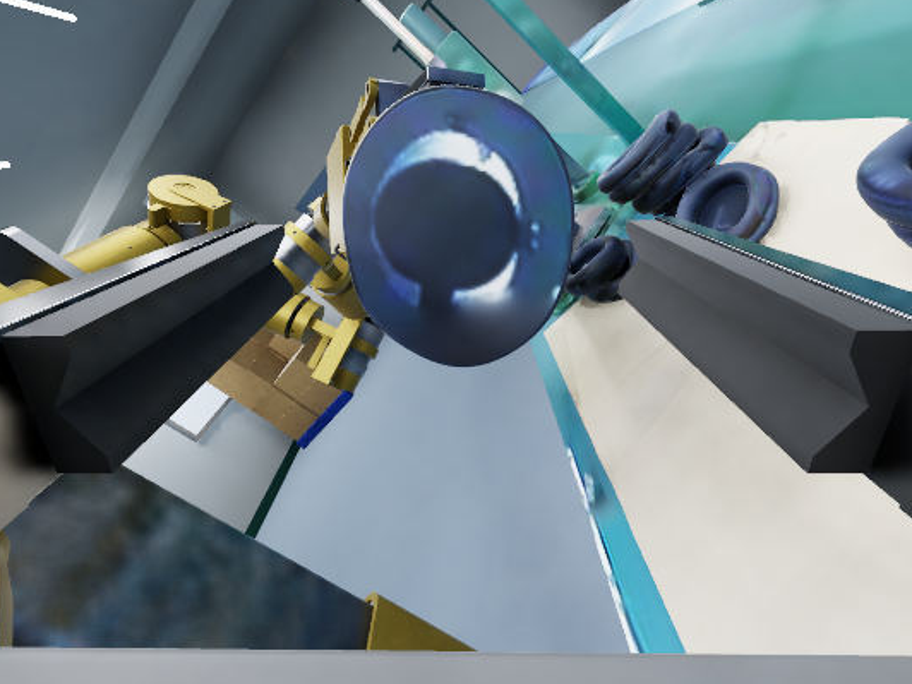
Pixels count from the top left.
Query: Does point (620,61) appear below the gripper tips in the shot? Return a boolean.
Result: False.
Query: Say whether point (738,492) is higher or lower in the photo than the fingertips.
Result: In the photo, point (738,492) appears lower than the fingertips.
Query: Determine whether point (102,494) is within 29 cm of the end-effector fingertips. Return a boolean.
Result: false
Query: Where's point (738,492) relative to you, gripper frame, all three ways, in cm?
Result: I'd say 16.4 cm to the right, 16.1 cm down and 6.5 cm forward.
